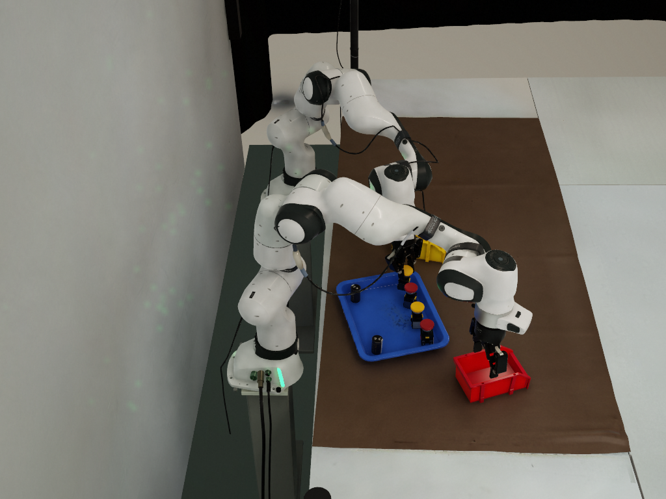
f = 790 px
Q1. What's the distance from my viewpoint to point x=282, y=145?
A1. 2.69m or so.

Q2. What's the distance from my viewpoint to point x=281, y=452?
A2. 2.50m or so.

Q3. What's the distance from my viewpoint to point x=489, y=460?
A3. 1.96m or so.

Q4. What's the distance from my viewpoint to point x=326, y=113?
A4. 2.76m or so.

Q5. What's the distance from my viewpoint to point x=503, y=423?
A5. 2.04m or so.

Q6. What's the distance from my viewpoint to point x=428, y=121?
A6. 3.17m or so.

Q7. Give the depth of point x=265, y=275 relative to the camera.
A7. Close to 2.08m.

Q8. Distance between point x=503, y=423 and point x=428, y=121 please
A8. Roughly 1.49m in a straight line.

